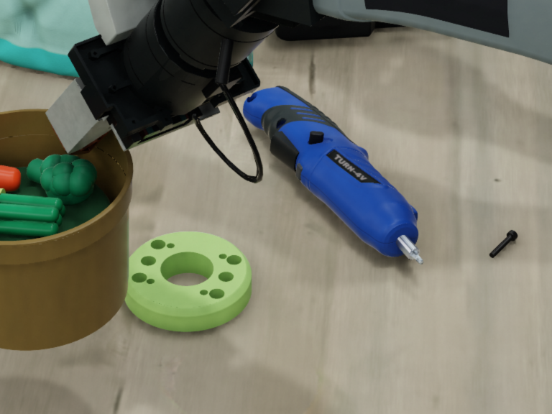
How far off is the black screw at pixel [510, 235] from whoever took this picture?
(a) 1.99 metres
(b) 0.98 metres
(c) 0.69 metres
(d) 1.40 metres
(d) 1.40 metres
hey which is further back, the blue electric screwdriver at pixel [303, 140] or the toy broccoli at pixel [59, 180]
(a) the toy broccoli
(b) the blue electric screwdriver
(b) the blue electric screwdriver
How far from the camera would you say the lime green round disc at pixel [144, 286] is?
(a) 1.33 metres
(b) 0.71 metres
(a) 1.33 metres
Check whether the distance from the camera to point [149, 344] is below 0.59 metres.
(a) Yes
(b) No
(b) No
Please tell me whether point [146, 149] or point [154, 14] is farther from the camera.
(a) point [146, 149]
(b) point [154, 14]
(a) point [146, 149]
the depth at point [514, 140]?
(a) 3.25 metres
(b) 2.21 metres
(c) 1.50 metres
(c) 1.50 metres
